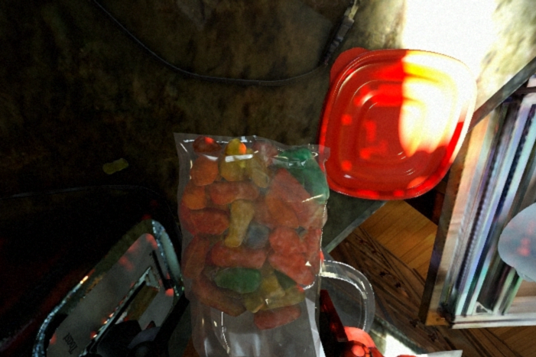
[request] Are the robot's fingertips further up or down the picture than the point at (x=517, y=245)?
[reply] down
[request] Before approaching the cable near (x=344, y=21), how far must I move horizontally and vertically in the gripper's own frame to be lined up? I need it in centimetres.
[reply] right: 7.5 centimetres, then up: 20.6 centimetres
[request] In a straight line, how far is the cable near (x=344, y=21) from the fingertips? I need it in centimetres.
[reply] 23.1 centimetres
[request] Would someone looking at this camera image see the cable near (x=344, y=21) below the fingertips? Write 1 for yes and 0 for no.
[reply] 0
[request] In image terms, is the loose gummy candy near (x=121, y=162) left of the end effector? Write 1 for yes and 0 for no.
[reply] 1
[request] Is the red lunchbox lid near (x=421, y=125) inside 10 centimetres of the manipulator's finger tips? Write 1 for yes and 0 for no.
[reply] 0
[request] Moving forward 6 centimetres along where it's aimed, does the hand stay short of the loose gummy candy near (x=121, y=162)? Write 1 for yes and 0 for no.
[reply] 1
